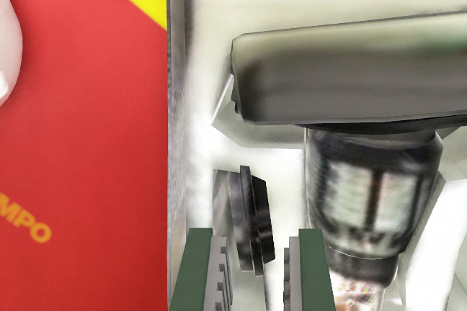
- point (x=374, y=167) left-right offset from the jaws (centimetres; use signs: + is right): 2.9
- remaining stroke from the jaw tips to the black ring located at (x=243, y=217) (centimetres): 2.5
- gripper advance to level with point (x=367, y=173) (centimetres): 2.9
